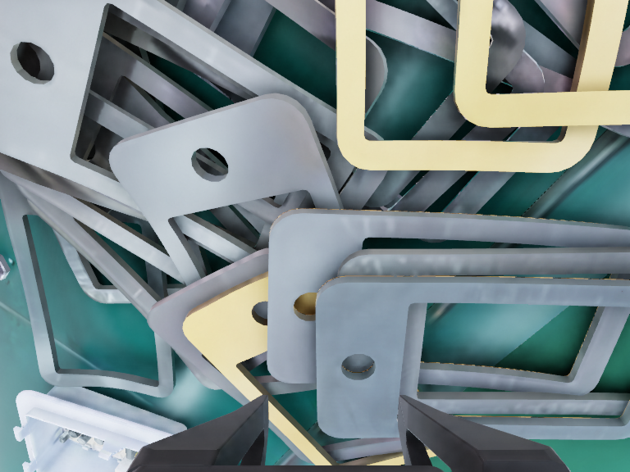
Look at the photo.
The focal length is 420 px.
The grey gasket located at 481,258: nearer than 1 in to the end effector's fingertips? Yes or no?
No.
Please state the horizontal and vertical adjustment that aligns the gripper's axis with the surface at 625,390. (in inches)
Go 6.2 in right and 0.8 in down.
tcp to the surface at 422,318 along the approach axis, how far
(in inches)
1.3 in.
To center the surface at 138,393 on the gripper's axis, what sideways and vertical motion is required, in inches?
You'd move 5.8 in left and 3.2 in down.
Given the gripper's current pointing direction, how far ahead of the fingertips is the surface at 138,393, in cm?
Something like 15.1 cm.
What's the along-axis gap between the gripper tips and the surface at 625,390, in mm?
51 mm.
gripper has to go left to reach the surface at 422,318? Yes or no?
No.
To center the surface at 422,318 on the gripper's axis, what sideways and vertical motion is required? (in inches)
Move the gripper 1.7 in right and 1.0 in up.
